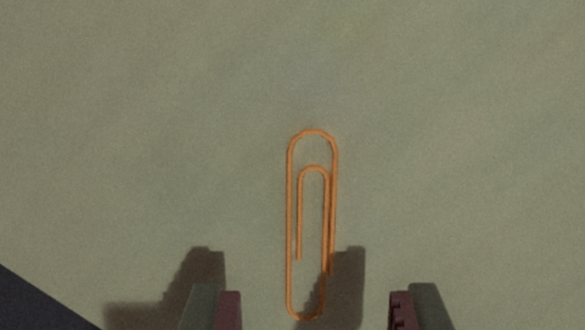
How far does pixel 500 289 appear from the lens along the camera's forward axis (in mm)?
149

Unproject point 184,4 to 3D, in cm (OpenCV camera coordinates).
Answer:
(-2.0, -2.9, 12.2)

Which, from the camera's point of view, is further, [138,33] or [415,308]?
[138,33]

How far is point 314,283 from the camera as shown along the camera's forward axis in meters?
0.15

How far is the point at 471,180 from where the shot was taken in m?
0.14

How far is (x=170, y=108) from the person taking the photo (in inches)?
5.15

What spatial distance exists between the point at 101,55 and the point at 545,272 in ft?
0.34

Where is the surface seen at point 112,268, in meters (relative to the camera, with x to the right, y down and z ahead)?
(-0.040, 0.023, 0.147)

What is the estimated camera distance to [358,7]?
122 mm

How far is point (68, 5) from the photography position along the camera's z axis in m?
0.12

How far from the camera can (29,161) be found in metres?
0.14

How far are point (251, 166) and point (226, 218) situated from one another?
0.044ft

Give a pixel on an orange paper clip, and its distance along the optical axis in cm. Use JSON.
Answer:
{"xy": [298, 182], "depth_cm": 13.5}

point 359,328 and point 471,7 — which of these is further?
point 359,328

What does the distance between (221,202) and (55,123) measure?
1.45 inches

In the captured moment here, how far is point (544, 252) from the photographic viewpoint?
0.475 feet

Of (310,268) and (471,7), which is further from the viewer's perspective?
(310,268)
